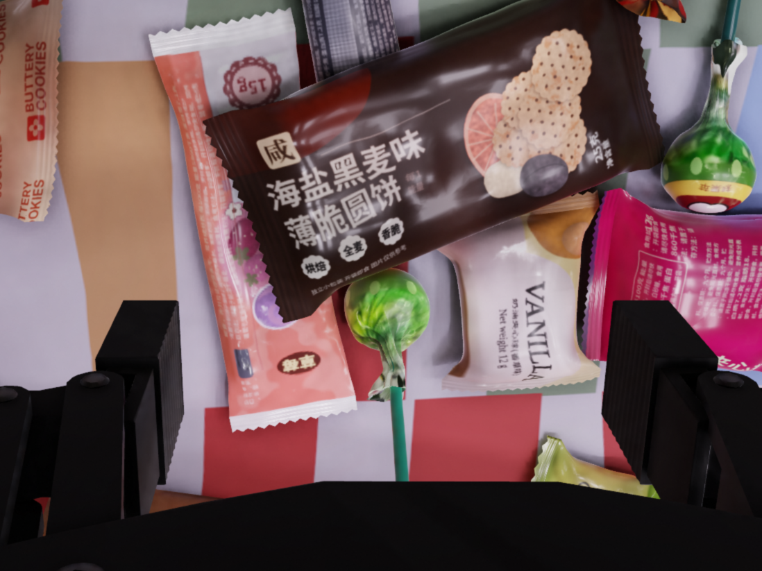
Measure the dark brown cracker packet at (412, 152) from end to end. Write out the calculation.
True span ≈ 12.1 cm
Edge pixels: (251, 220), (642, 57)
Span in pixels = √((642 − 251)² + (220 − 57)²) = 424 px
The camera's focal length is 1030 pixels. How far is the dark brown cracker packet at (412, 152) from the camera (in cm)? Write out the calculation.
Depth = focal length × true span ÷ span in pixels = 1030 × 12.1 ÷ 424 = 29.4 cm
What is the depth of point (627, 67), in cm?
29.1
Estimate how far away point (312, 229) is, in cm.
27.1
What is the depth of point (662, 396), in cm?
12.7
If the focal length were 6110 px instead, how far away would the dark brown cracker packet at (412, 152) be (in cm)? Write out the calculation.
Depth = focal length × true span ÷ span in pixels = 6110 × 12.1 ÷ 424 = 174.4 cm
